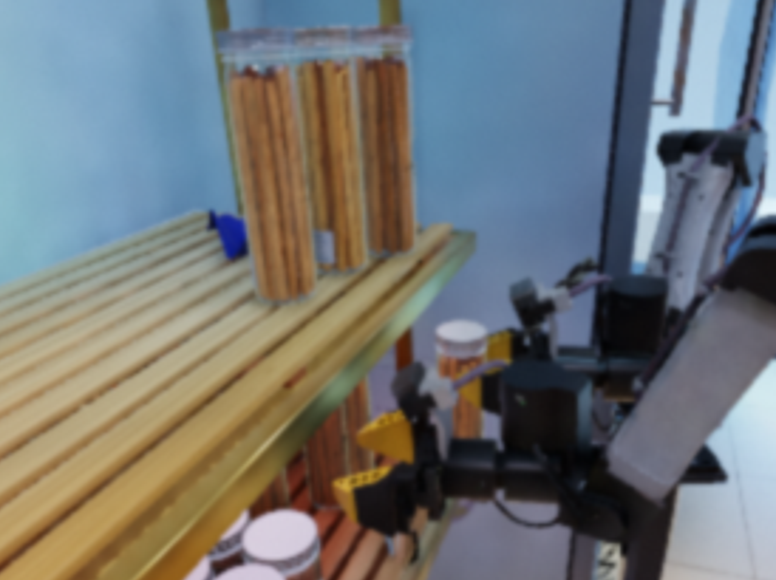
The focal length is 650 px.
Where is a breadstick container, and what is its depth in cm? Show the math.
Location: (253, 80)
Edge pixels: (257, 51), (288, 305)
Size in the image = sqrt((288 - 257)**2 + (305 - 51)**2) = 256 px
Actual size ~ 18.6 cm
Distance = focal length * actual size / size in the image = 650 * 18.6 / 256 = 47.2 cm
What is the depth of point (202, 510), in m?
0.330
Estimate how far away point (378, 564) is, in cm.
75.6
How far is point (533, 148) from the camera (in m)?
0.976
